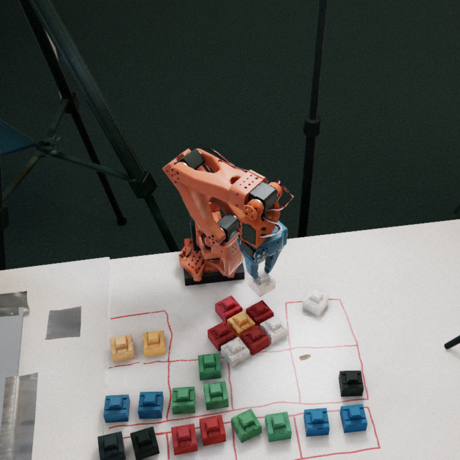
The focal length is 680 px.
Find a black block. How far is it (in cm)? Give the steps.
Position in the image: (141, 441)
Endpoints: (141, 430), (148, 457)
Size in the image = sqrt((148 - 141)**2 + (457 - 430)**2) = 28 px
Physical size ~ 3.7 cm
Distance from the camera = focal length * physical size / size in the image = 680 * 3.7 / 28 = 89.9 cm
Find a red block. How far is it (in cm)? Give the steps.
Position in the image: (217, 435)
Endpoints: (209, 417), (215, 443)
Size in the image = sqrt((215 - 209)**2 + (443 - 417)**2) = 27 px
Physical size ~ 3.7 cm
Distance from the camera = focal length * physical size / size in the image = 680 * 3.7 / 27 = 93.2 cm
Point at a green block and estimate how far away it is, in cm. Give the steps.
Position in the image: (187, 404)
Endpoints: (183, 386), (183, 413)
Size in the image = 413 - 386 = 27 px
Physical size ~ 3.7 cm
Distance from the camera = focal length * physical size / size in the image = 680 * 3.7 / 27 = 93.2 cm
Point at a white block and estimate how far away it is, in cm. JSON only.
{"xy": [259, 286], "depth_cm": 107.0}
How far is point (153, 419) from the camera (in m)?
0.967
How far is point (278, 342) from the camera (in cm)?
107.1
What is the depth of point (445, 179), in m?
2.527
